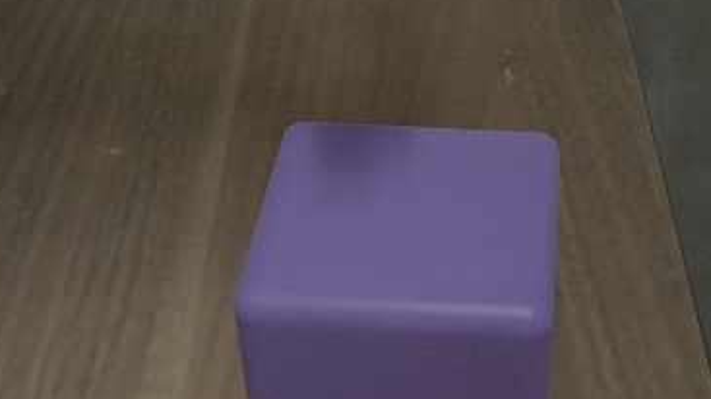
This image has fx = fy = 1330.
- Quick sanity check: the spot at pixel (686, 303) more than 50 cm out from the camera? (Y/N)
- N
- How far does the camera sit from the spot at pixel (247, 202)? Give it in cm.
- Roughly 32.1 cm from the viewpoint.
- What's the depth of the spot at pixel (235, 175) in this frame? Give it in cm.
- Around 33.0 cm.
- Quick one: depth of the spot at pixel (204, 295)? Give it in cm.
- It's roughly 29.6 cm from the lens.
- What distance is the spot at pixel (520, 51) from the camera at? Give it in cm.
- It's 36.7 cm away.
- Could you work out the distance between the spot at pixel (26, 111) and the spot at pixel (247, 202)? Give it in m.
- Best guess: 0.073 m.
